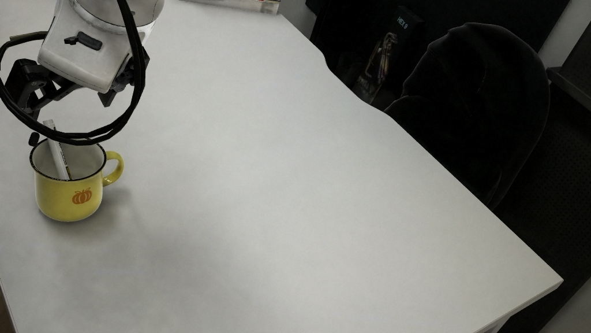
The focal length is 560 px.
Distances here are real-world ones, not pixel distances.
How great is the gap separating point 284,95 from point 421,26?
1.736 ft

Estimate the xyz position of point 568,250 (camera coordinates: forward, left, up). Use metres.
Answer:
(1.225, -0.601, -0.185)

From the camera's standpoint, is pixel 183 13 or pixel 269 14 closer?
pixel 183 13

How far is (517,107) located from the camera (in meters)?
1.094

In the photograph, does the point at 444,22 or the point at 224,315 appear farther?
the point at 444,22

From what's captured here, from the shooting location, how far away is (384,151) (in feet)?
3.602

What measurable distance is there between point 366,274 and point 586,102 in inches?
23.54

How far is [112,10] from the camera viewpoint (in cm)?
47.6

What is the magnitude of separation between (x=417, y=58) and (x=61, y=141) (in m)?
1.211

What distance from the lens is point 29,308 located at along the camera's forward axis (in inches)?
26.43

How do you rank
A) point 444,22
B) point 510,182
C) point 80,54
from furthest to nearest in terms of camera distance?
point 444,22 > point 510,182 > point 80,54

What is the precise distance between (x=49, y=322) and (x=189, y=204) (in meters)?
0.268

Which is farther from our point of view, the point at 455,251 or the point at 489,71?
the point at 489,71

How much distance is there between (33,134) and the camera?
47.1 cm

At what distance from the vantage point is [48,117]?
932 mm

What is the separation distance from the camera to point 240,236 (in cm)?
84.1

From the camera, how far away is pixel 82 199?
76.0 centimetres

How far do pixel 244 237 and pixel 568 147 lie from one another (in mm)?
761

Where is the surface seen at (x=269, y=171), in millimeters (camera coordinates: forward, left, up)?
(968, 46, -9)

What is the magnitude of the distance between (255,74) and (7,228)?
0.607m

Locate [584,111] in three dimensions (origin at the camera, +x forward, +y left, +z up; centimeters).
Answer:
(114.6, -59.7, 11.4)

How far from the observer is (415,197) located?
1015 mm

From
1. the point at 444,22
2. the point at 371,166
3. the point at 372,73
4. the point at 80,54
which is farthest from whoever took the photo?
the point at 372,73
